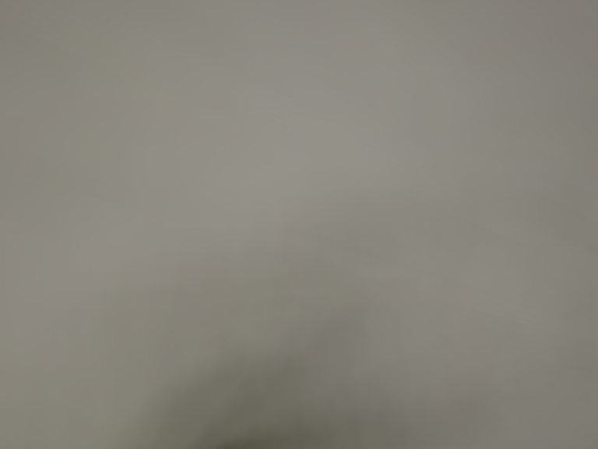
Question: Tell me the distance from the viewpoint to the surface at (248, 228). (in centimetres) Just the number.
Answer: 24.6

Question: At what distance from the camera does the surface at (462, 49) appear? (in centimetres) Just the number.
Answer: 29.8

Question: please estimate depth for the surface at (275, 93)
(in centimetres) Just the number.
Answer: 27.9

